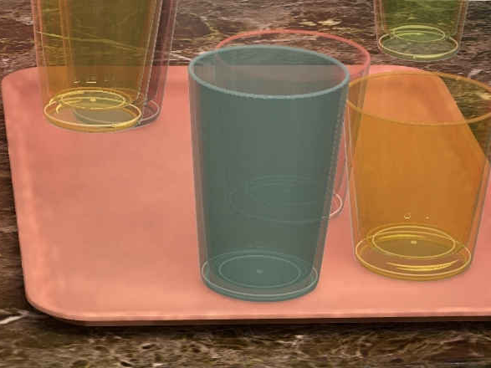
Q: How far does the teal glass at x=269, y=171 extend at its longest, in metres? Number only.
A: 0.13
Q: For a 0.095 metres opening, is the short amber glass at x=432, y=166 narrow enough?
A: yes
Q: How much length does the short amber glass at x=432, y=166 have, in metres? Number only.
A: 0.11
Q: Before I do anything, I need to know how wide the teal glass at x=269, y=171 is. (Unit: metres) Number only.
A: 0.07
